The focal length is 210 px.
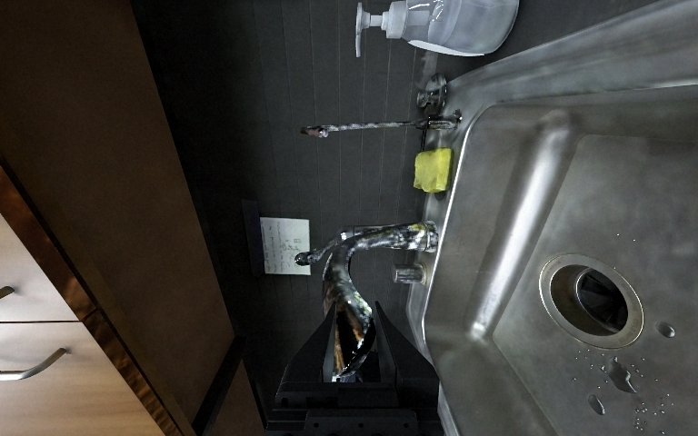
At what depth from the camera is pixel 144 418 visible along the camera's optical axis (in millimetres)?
359

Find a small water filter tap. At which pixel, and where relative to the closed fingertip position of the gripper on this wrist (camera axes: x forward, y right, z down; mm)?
(436,123), offset (143, 132, -228)

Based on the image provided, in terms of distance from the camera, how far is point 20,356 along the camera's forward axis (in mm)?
285

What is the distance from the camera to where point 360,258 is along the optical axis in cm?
59.4

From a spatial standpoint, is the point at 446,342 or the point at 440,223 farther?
the point at 446,342

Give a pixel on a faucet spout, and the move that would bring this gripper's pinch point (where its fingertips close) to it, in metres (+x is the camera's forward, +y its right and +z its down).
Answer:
(353,312), offset (-0.005, -0.001, 0.002)

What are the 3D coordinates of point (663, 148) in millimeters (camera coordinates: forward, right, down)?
(205, 307, -68)

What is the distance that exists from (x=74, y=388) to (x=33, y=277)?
222mm

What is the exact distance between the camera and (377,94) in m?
0.427

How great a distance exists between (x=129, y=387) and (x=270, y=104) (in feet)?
1.736

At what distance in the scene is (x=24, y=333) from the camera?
0.267 m

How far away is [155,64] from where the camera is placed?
1.323ft

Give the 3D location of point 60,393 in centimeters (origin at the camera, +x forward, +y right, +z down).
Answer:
(32.2, -44.1, 26.9)

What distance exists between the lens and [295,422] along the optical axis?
3.83 inches

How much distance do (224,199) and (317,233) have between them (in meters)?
0.240

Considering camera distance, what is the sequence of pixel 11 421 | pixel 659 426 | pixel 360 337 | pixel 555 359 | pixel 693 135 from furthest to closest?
pixel 11 421 > pixel 555 359 > pixel 659 426 > pixel 693 135 > pixel 360 337

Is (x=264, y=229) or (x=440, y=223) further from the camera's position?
(x=264, y=229)

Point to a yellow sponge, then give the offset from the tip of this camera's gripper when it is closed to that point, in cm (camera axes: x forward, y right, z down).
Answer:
[429,168], offset (18.1, 13.6, -16.7)

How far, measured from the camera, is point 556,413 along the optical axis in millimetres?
308

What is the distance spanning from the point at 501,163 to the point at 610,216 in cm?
13.6
